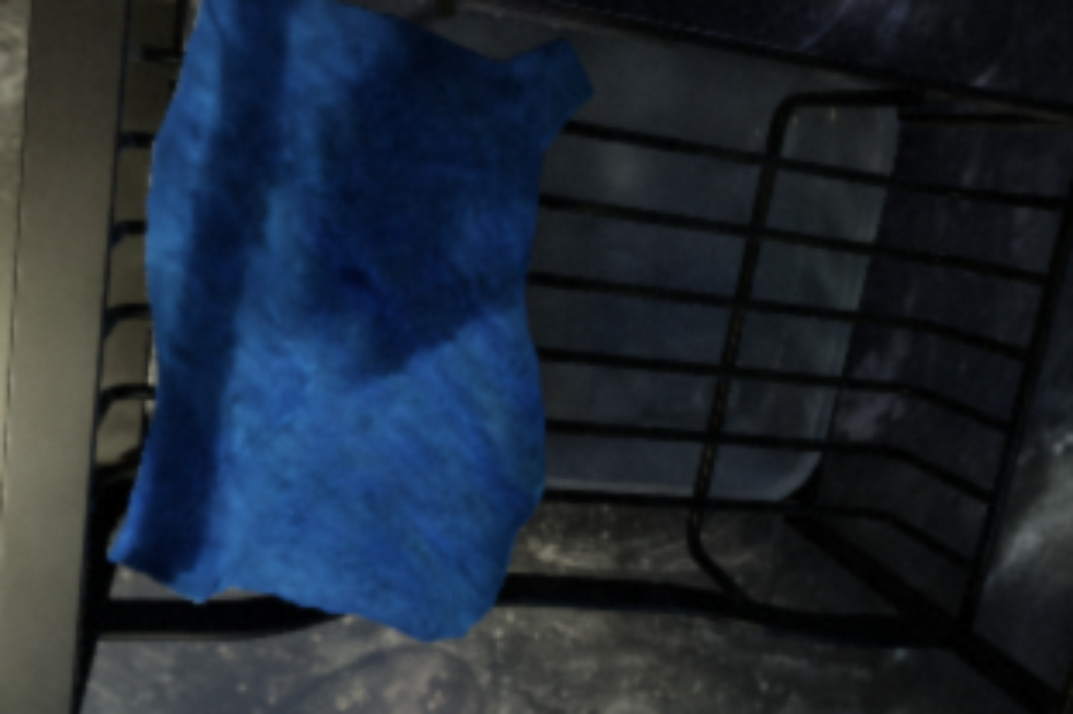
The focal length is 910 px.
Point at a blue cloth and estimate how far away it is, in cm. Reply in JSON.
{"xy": [350, 315], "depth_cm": 15.0}
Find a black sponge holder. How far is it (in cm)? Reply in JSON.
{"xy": [81, 1], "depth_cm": 10.3}
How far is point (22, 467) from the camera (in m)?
0.112
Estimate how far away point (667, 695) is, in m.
0.252
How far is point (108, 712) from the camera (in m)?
0.217
